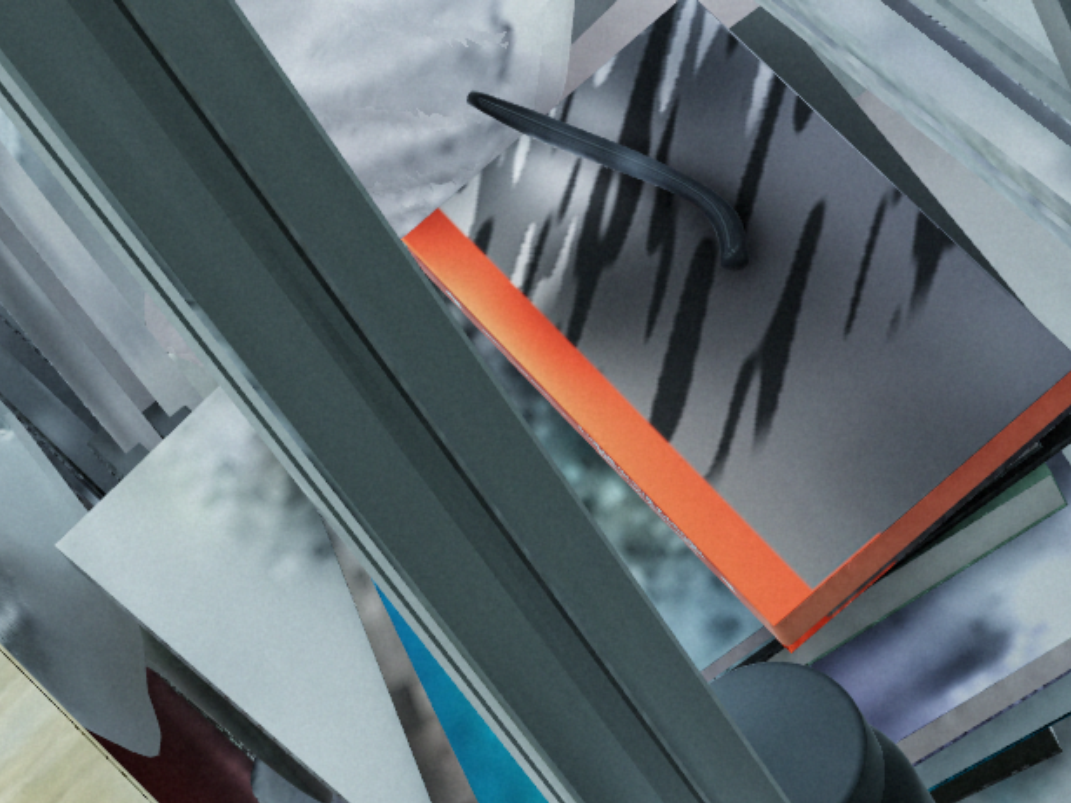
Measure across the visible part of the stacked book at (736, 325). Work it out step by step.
Real size: about 14.2 cm
Opposite edges: (602, 456), (889, 179)
Size in the image = sqrt((889 - 602)^2 + (456 - 179)^2) = 399 px
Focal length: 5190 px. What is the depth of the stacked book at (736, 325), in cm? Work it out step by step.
Distance = focal length * real size / size in the image = 5190 * 14.2 / 399 = 184.7 cm
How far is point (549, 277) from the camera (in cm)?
187.9
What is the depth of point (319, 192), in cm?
107.0
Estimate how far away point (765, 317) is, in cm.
183.7
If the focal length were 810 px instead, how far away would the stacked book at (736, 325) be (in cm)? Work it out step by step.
Distance = focal length * real size / size in the image = 810 * 14.2 / 399 = 28.8 cm
